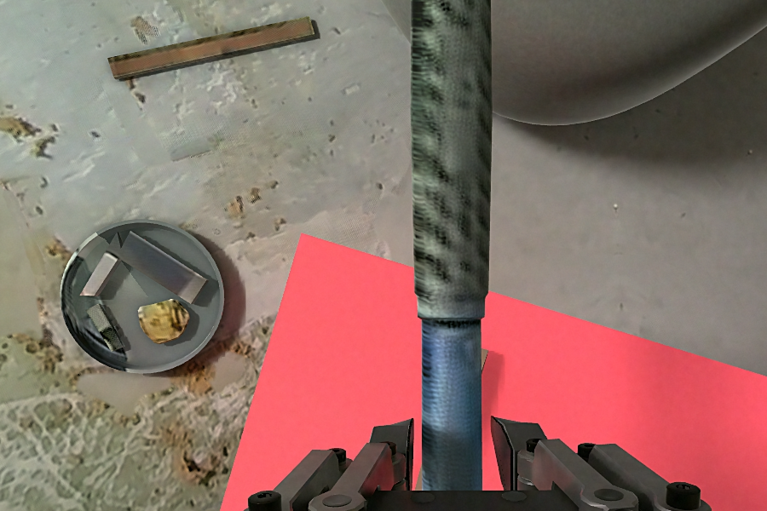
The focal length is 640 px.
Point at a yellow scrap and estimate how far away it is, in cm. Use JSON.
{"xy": [166, 327], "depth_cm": 74.5}
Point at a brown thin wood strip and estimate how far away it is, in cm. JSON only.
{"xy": [124, 69], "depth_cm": 74.1}
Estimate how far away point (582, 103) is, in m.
0.665
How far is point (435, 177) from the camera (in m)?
0.213
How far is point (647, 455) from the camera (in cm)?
35.6
